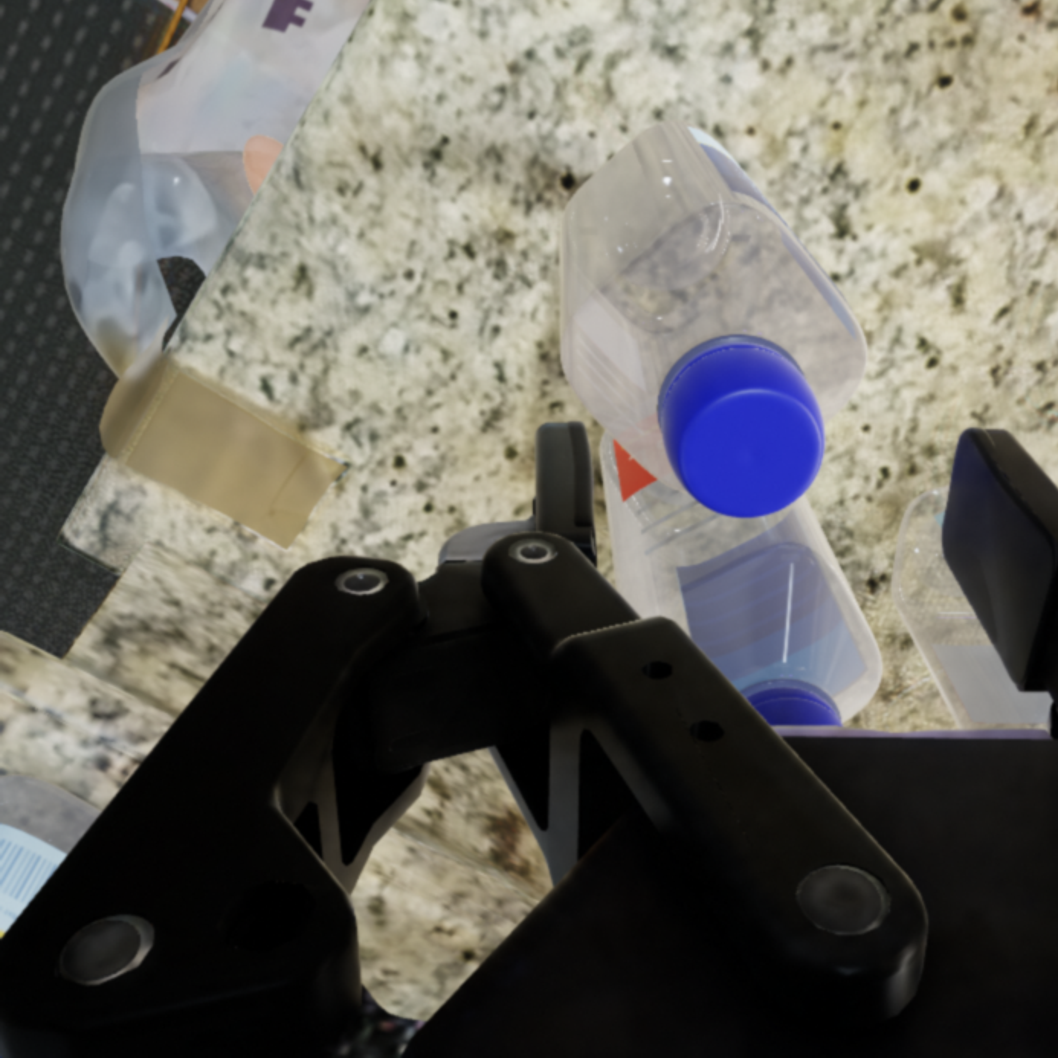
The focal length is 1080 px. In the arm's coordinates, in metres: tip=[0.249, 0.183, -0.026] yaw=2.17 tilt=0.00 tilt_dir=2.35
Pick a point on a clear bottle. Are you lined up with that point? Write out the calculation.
Clear bottle: at (706, 237)
Where the gripper would land: (734, 404)
Offset right in the image ≈ -0.001 m
Offset up in the image ≈ 0.020 m
Image right, in the arm's axes = (cos(yaw), sin(yaw)) = (cos(2.17), sin(2.17)) = (-0.564, 0.826)
Image up, in the arm's axes = (-sin(yaw), cos(yaw)) = (-0.826, -0.564)
Move = offset right × image right + offset up × image up = -0.001 × (-0.564, 0.826) + 0.020 × (-0.826, -0.564) = (-0.016, -0.012) m
Goal = tip + move = (0.249, 0.183) + (-0.016, -0.012) = (0.233, 0.171) m
Length of the move = √((-0.016)² + (-0.012)²) = 0.02000 m
Lined up (within 0.02 m)? 0.02000 ≥ 0.02, so no
